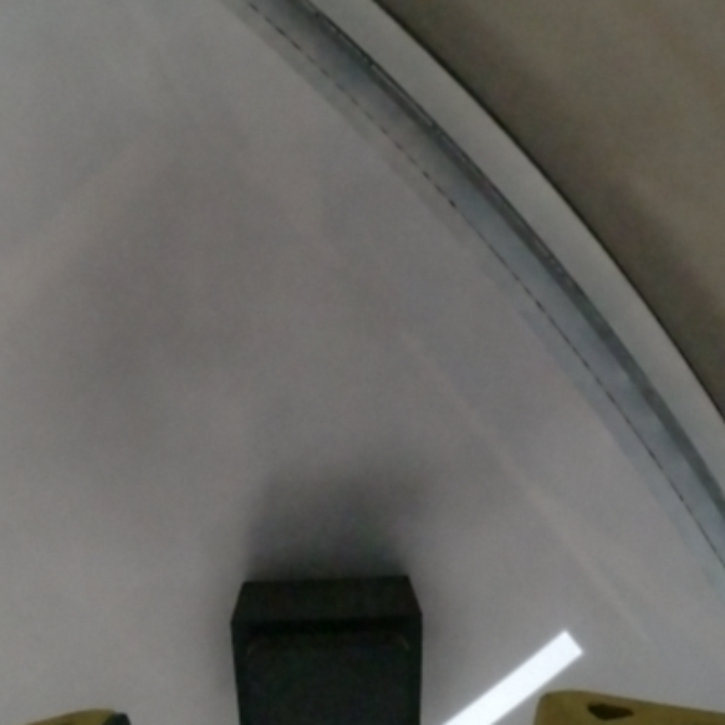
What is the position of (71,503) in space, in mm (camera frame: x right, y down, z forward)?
(-55, 26, 121)

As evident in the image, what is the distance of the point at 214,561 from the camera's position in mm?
123

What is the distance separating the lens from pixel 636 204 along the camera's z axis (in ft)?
0.570

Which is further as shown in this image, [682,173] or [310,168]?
[682,173]

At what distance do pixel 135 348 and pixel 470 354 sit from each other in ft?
0.200

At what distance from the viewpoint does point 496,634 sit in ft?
0.418

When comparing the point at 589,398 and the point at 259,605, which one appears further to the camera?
the point at 589,398

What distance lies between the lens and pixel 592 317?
14.6cm

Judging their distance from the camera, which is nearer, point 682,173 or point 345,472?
point 345,472

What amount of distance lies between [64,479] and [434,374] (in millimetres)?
72

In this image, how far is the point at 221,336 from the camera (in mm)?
122

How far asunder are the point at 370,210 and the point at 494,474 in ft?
0.175

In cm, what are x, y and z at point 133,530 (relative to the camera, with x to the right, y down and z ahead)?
(-4.3, 3.1, 12.2)

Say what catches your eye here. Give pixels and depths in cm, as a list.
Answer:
- small black toy brick [336, 653]: 10.1 cm

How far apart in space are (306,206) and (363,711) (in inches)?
3.43

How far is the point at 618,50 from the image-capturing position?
13.0 cm

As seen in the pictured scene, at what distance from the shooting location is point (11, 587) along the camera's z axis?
0.121m

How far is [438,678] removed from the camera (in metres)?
0.127
